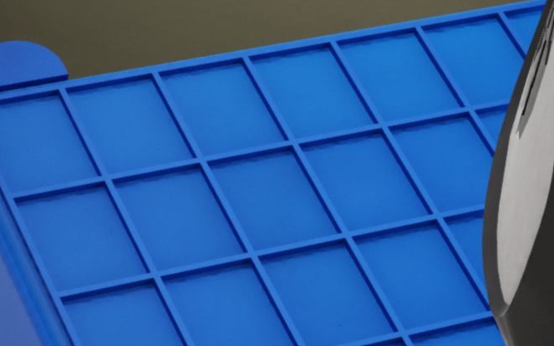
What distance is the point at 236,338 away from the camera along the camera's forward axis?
0.579 metres

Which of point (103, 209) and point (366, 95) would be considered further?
point (366, 95)

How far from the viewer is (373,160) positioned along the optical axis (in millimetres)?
627

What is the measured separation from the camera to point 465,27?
66.7 cm

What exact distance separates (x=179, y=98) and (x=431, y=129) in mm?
63

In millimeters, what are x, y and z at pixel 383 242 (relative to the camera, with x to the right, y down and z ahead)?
(25, 17, 608)

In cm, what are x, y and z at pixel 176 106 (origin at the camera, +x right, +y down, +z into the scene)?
(-2.5, -1.6, 62.8)

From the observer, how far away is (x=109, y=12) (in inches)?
39.89

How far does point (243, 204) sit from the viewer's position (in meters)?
0.609

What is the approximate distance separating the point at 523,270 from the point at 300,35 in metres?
0.673

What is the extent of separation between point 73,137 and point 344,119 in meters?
0.069

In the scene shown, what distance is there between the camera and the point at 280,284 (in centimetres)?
59.3

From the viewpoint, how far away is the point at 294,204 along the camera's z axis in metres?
0.612

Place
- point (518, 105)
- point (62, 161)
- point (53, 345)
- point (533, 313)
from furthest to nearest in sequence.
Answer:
point (62, 161)
point (53, 345)
point (518, 105)
point (533, 313)

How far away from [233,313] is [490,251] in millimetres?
212

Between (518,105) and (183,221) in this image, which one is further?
(183,221)

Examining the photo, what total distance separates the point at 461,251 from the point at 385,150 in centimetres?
3.7

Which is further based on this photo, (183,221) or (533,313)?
(183,221)

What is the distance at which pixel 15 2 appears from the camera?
1.008 meters

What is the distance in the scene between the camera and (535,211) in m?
0.352

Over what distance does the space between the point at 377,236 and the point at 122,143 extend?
6.5 cm

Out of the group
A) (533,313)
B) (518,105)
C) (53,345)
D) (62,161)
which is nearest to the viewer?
(533,313)

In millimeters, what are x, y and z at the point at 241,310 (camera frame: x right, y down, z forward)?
(-8, 31, 586)
